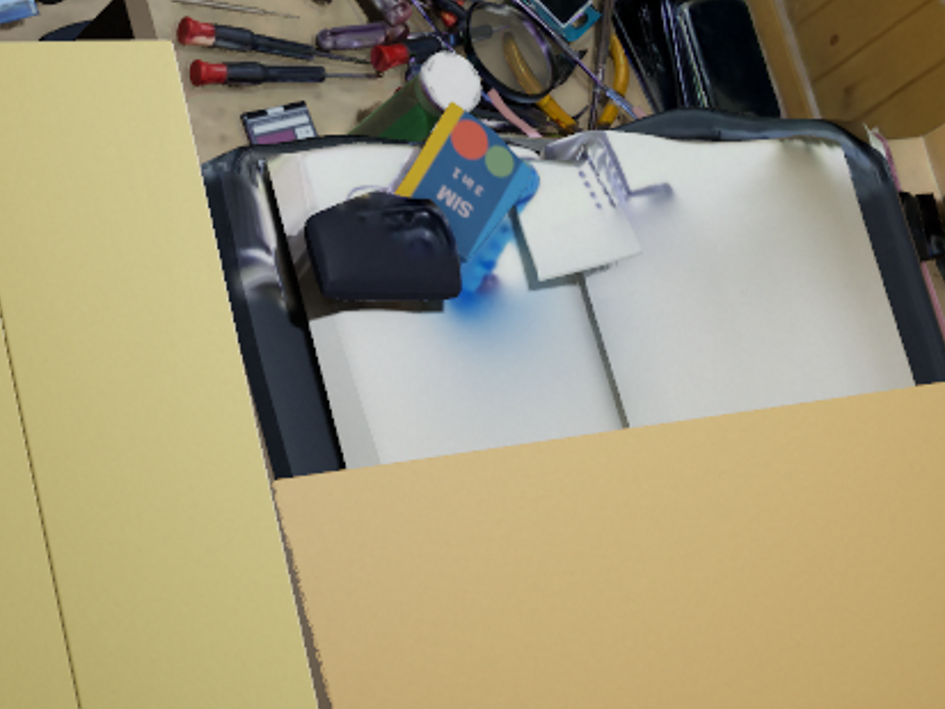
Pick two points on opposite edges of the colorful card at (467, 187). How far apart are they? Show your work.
Actual size ≈ 5.4 cm
Edges: (421, 151), (504, 217)
Size in the image = sqrt((504 - 421)^2 + (217 - 151)^2) = 106 px
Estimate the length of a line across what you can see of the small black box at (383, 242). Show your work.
Actual size ≈ 5.4 cm
Edges: (383, 192), (383, 301)
Size in the image = 301 - 192 = 109 px
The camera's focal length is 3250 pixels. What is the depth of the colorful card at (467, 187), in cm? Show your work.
Depth = focal length * actual size / size in the image = 3250 * 5.4 / 106 = 165.6 cm
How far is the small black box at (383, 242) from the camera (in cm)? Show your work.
Depth = focal length * actual size / size in the image = 3250 * 5.4 / 109 = 161.0 cm
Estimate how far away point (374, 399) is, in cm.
156.0
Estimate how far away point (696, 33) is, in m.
1.92
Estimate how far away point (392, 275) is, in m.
1.56
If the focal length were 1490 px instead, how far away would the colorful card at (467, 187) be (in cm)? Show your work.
Depth = focal length * actual size / size in the image = 1490 * 5.4 / 106 = 75.9 cm
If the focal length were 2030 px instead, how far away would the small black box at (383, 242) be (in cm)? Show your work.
Depth = focal length * actual size / size in the image = 2030 * 5.4 / 109 = 100.6 cm
